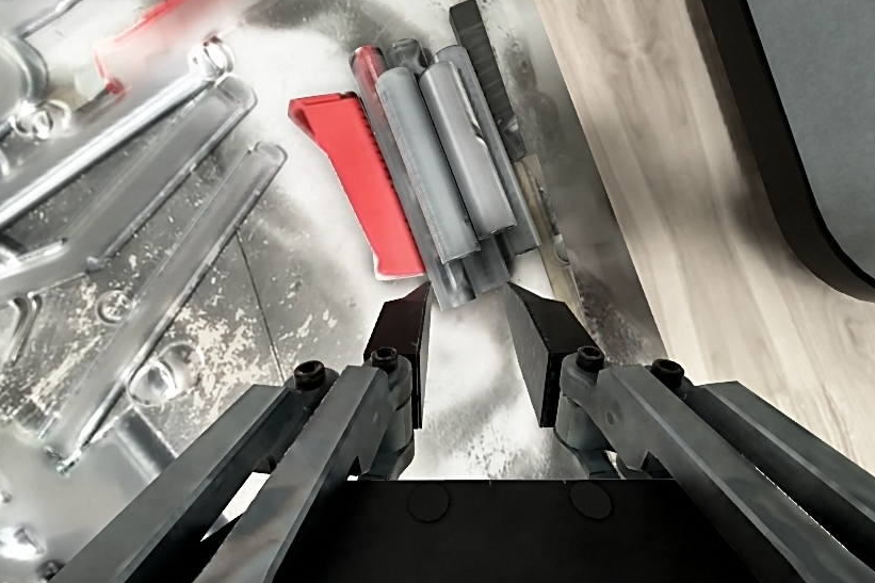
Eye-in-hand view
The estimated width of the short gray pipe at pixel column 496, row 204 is 2.1 cm.
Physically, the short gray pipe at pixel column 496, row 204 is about 9.3 cm in length.
